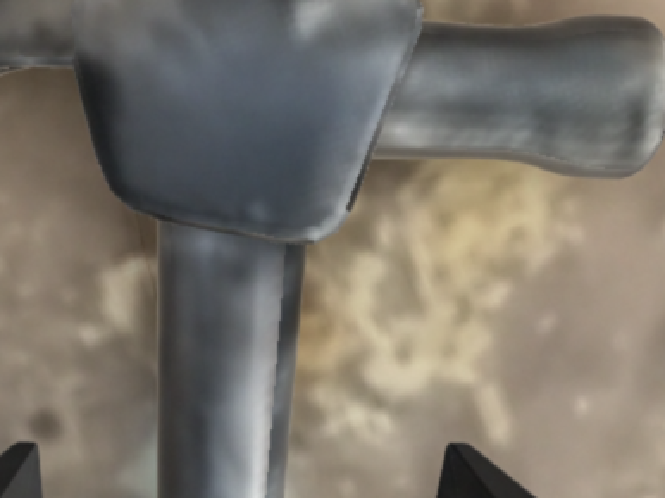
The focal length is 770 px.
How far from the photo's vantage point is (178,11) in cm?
9.0

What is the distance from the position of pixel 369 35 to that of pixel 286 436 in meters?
0.059

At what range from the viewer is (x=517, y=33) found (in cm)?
10.4

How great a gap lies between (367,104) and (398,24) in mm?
10

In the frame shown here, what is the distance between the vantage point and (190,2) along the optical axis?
90 mm

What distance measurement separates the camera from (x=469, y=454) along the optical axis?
0.349 feet

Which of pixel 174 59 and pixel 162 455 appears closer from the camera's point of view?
pixel 174 59

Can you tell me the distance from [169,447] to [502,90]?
6.7cm

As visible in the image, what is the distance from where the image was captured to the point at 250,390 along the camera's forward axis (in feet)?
0.348

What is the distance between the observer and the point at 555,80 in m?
0.101

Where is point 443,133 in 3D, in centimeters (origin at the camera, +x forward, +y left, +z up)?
(10.2, -1.4, 1.5)

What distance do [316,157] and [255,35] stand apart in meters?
0.017

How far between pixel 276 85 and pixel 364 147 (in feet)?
0.044

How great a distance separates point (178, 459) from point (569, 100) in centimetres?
7.2

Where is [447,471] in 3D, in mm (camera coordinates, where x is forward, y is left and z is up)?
(111, -16, -31)

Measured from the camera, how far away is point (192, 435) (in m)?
0.107

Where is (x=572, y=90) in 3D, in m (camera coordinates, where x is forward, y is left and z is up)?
(0.101, -0.030, 0.020)

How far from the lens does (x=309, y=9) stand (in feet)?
0.301

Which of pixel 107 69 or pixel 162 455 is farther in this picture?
pixel 162 455

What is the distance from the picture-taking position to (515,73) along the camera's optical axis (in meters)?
0.101
